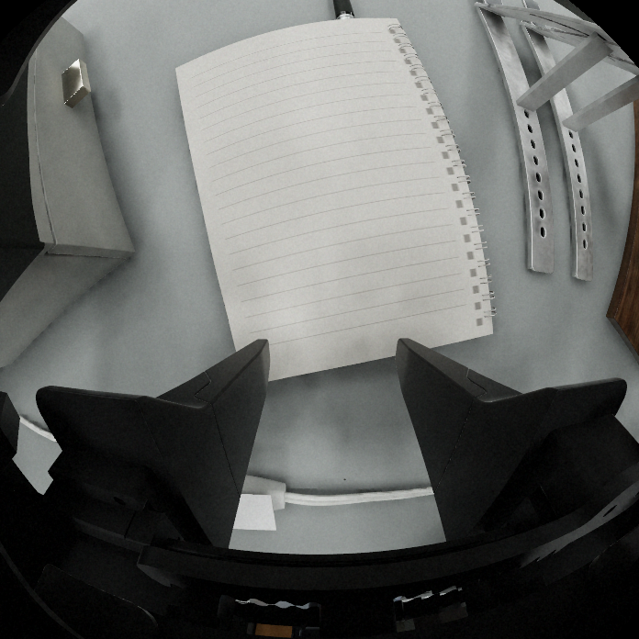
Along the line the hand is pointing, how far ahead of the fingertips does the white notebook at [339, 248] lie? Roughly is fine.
About 0.03 m.
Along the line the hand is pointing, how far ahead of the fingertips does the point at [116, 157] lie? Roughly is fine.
About 0.07 m.
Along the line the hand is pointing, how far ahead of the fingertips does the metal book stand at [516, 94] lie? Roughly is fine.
About 0.07 m.
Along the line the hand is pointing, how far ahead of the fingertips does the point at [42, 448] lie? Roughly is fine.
About 0.01 m.
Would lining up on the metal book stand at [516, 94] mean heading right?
Yes
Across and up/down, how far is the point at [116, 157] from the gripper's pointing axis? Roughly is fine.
You'd move 0.13 m left and 0.10 m up.
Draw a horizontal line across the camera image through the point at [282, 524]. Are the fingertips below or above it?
The fingertips appear above the point at [282, 524] in the camera image.
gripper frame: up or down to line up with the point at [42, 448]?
It's down in the gripper's frame.
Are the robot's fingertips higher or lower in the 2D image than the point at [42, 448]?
In the 2D image, the robot's fingertips appear higher than the point at [42, 448].
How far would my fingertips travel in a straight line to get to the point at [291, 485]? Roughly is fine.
Estimated at 0.11 m.
